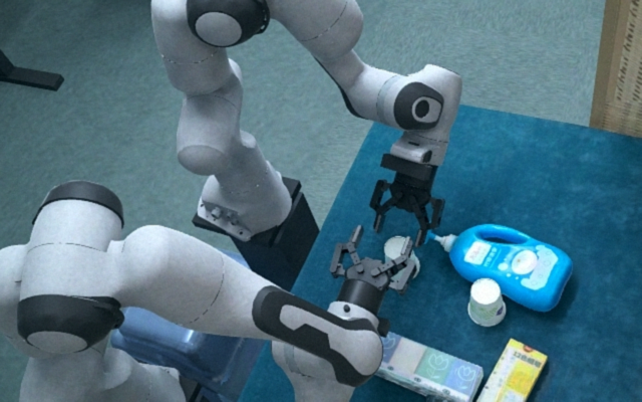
### Grasp planning: width of the white paper cup at x=486, y=294?
A) 0.06 meters
B) 0.13 meters
A) 0.06 meters

### Tell me how far into the scene the blue detergent bottle at x=541, y=275 sits, measured from the camera.
A) 1.36 meters
B) 0.79 meters
A) 1.36 meters

